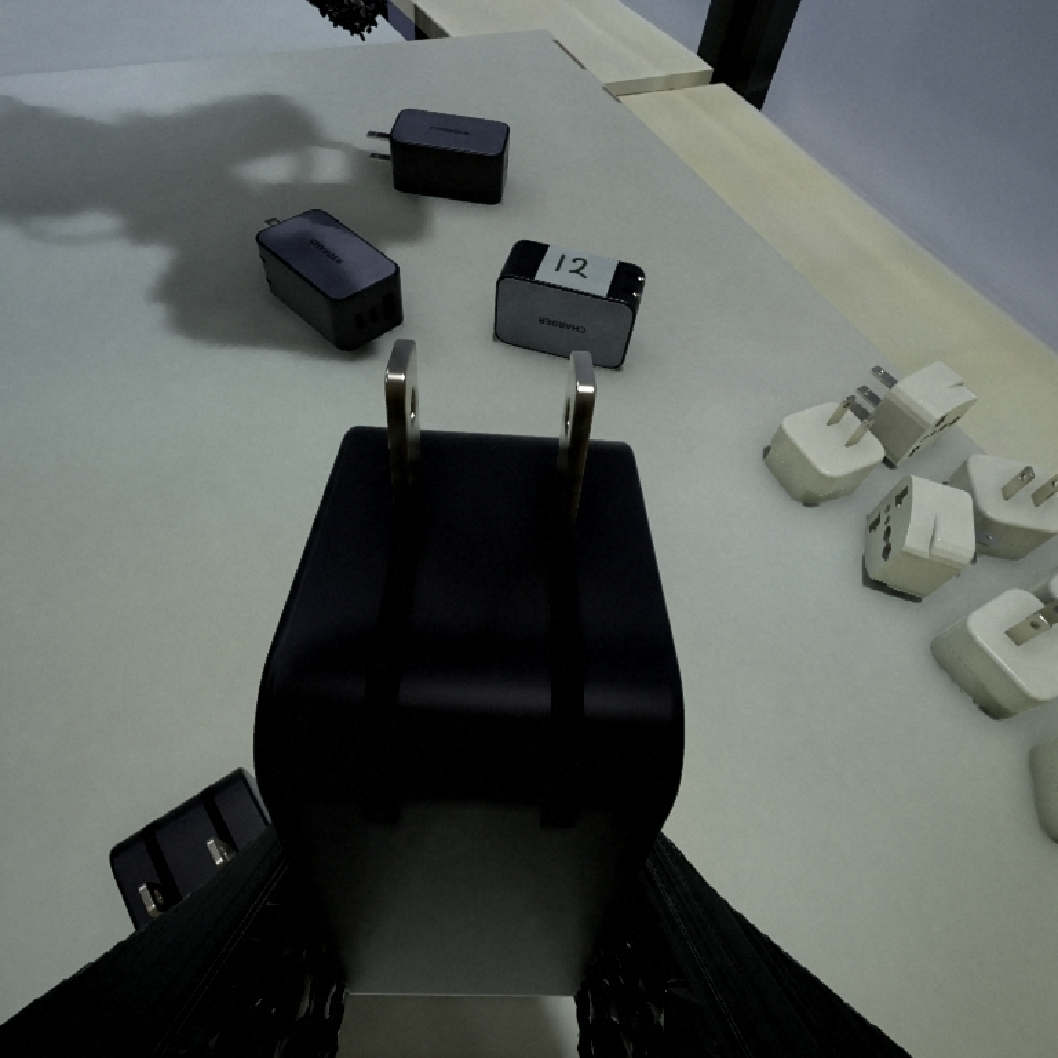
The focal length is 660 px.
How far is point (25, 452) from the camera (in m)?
0.27
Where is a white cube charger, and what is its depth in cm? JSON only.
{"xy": [1018, 656], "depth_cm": 23.1}
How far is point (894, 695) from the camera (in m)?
0.24
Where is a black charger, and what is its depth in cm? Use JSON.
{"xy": [475, 174], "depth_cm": 37.9}
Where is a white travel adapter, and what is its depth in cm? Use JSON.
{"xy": [930, 404], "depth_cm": 28.1}
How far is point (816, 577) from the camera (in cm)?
27.0
